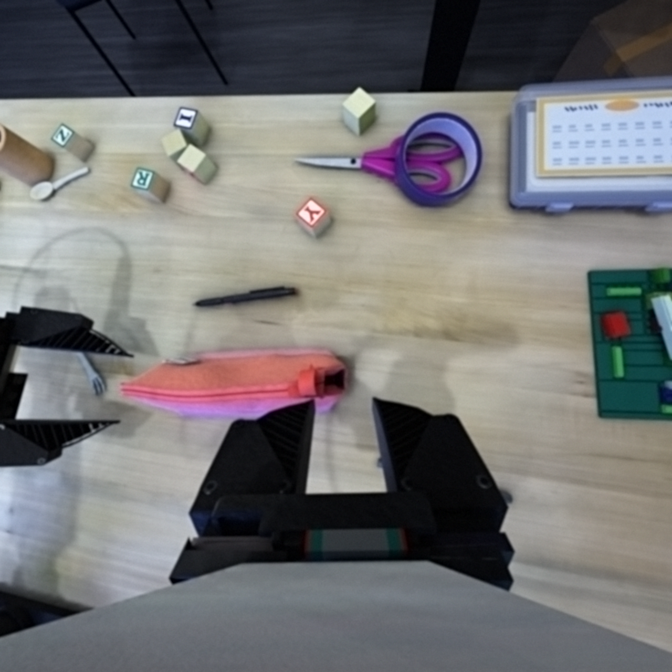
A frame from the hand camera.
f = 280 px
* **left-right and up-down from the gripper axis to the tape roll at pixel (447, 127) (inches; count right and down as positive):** (4.8, -7.9)
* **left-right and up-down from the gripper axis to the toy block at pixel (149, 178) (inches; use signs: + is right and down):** (-9.8, -5.9)
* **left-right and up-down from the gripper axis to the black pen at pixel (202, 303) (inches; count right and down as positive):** (-6.9, -0.3)
